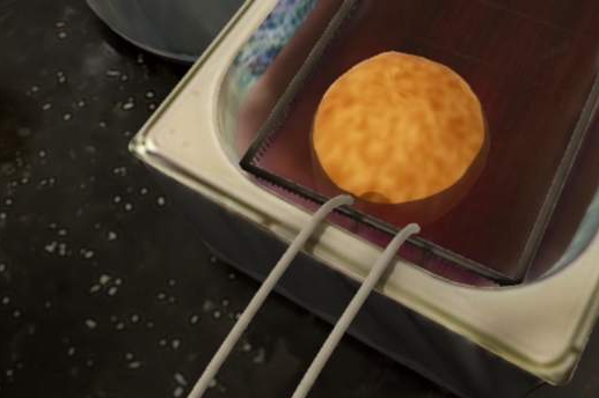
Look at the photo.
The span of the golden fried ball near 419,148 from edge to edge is 7 cm.
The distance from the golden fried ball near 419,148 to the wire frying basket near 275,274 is 8 cm.
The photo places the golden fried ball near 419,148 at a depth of 23 cm.
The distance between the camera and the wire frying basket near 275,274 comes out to 20 cm.
